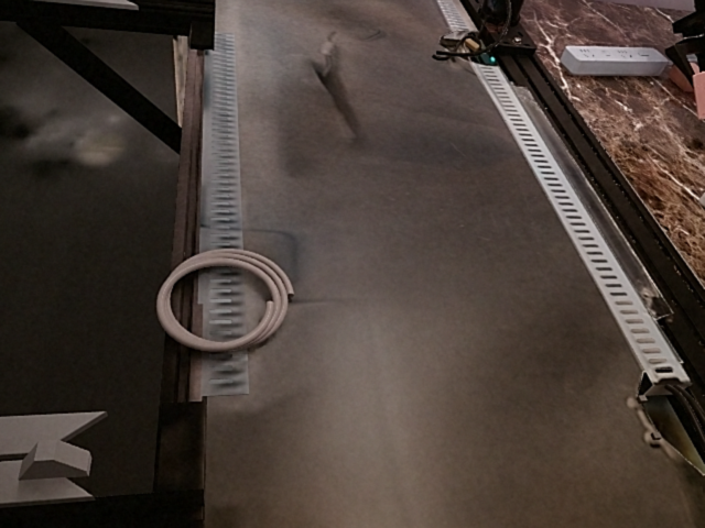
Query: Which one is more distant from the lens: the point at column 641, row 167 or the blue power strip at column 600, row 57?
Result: blue power strip at column 600, row 57
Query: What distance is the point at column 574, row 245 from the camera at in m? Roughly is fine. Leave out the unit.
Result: 0.61
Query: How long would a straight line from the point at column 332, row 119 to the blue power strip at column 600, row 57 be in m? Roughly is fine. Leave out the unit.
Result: 0.46
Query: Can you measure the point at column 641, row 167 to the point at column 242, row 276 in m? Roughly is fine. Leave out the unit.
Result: 0.54
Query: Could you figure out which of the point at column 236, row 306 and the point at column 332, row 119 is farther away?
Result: point at column 332, row 119
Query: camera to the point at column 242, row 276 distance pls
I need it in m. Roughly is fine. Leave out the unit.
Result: 0.51
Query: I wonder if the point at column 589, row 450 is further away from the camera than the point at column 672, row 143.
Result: no
